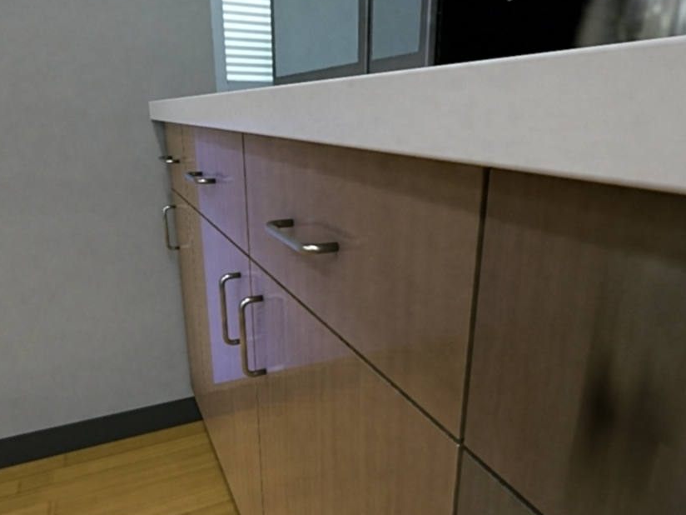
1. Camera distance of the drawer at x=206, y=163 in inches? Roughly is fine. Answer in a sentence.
By my estimate, the drawer at x=206, y=163 is 33 inches from the camera.
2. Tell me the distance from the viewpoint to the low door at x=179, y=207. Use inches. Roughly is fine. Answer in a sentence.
The distance between the lens and the low door at x=179, y=207 is 46 inches.
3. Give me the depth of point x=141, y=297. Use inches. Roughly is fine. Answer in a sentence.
The range from the camera to point x=141, y=297 is 50 inches.
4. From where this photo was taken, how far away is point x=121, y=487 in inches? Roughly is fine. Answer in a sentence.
The z-distance from the camera to point x=121, y=487 is 46 inches.
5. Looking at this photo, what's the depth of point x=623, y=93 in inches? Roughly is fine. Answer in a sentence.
Relative to the camera, point x=623, y=93 sits at a depth of 6 inches.
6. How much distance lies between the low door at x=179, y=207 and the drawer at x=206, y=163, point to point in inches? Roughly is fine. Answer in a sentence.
The low door at x=179, y=207 and the drawer at x=206, y=163 are 14 inches apart.
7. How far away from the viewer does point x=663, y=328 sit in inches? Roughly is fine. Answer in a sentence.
By my estimate, point x=663, y=328 is 7 inches from the camera.
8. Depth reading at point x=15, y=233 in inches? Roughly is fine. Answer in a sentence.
The depth of point x=15, y=233 is 44 inches.
